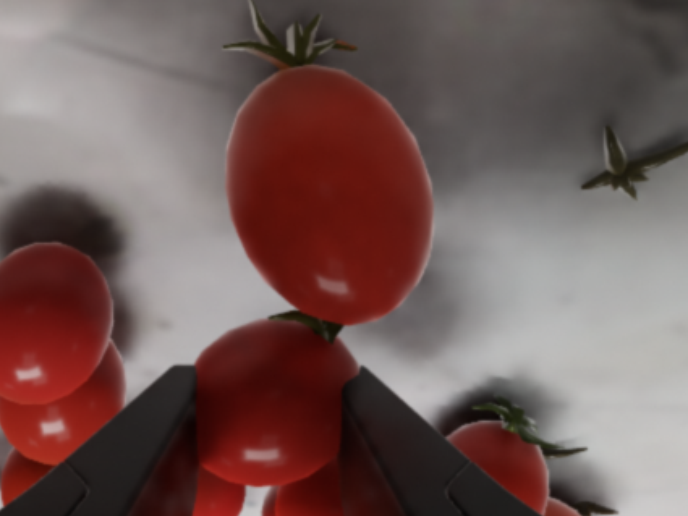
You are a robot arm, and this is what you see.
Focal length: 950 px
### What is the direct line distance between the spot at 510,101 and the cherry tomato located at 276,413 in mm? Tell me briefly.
About 57mm apart.

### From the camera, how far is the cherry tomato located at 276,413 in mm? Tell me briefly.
Maybe 129mm.

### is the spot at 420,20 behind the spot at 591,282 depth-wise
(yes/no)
No.

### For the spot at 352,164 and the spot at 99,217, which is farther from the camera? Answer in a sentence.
The more distant is the spot at 99,217.

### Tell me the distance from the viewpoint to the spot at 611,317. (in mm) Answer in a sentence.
It's 175mm away.

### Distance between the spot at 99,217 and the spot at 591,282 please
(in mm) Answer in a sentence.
I'd say 85mm.

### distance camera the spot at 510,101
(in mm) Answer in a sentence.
I'd say 142mm.

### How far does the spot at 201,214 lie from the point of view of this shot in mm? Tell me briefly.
Close to 157mm.

